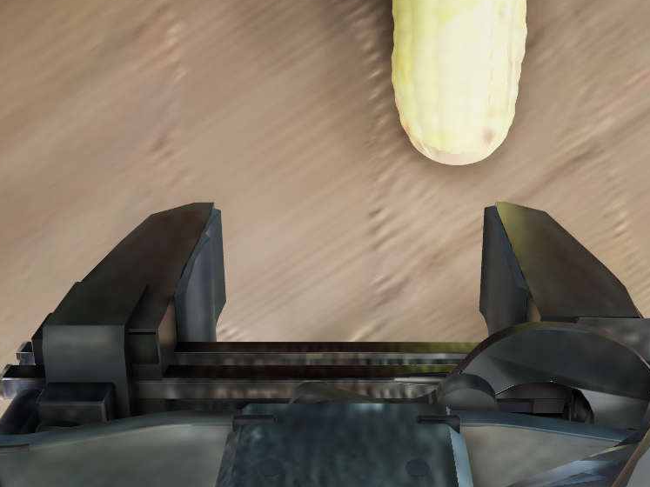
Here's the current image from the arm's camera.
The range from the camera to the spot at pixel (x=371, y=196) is 0.232 m.
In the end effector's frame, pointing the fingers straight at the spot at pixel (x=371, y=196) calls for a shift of 0.004 m right and 0.014 m down.
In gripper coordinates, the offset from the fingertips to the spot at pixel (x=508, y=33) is 0.037 m right, 0.036 m up and 0.048 m forward.
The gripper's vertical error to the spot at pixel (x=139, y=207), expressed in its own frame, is 0.017 m down.
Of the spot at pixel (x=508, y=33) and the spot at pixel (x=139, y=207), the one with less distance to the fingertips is the spot at pixel (x=508, y=33).
